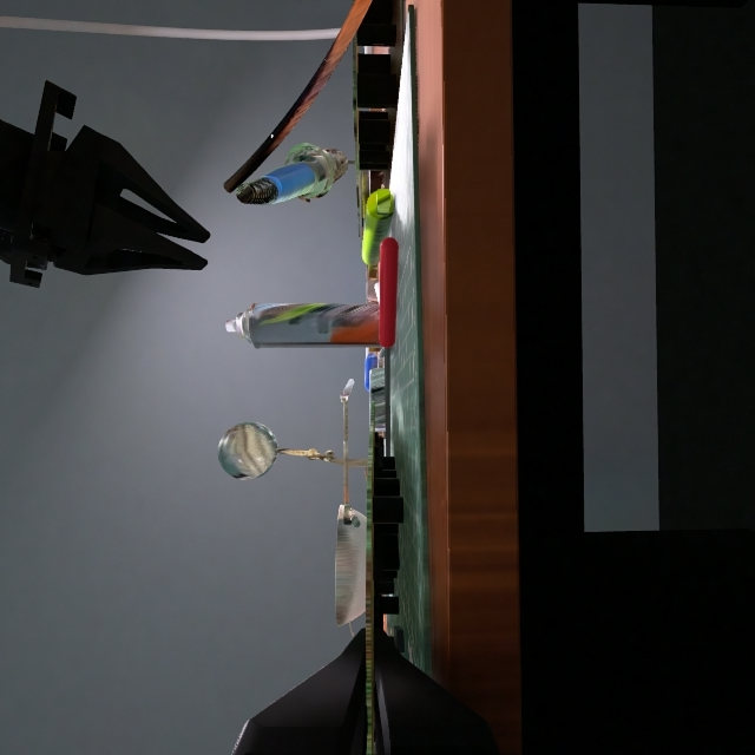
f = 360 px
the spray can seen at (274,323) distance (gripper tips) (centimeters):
28.4
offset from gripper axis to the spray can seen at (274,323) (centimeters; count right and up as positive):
[-10.0, 16.1]
